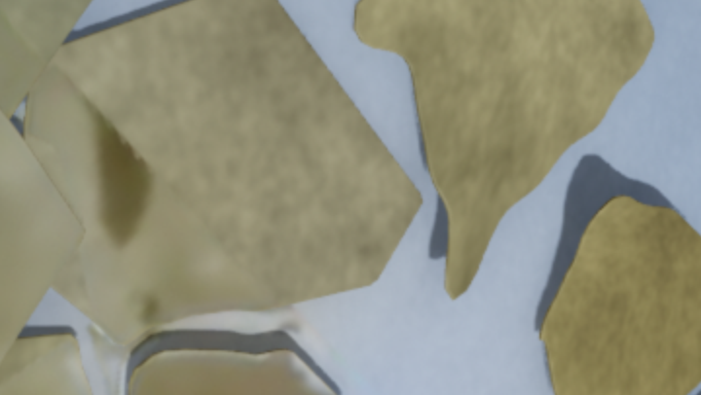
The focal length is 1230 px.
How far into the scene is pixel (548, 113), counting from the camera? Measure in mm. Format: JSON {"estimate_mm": 319}
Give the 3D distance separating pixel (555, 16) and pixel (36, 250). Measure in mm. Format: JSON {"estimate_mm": 154}
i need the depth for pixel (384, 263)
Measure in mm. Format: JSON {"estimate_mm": 285}
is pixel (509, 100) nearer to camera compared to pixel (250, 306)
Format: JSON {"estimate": false}
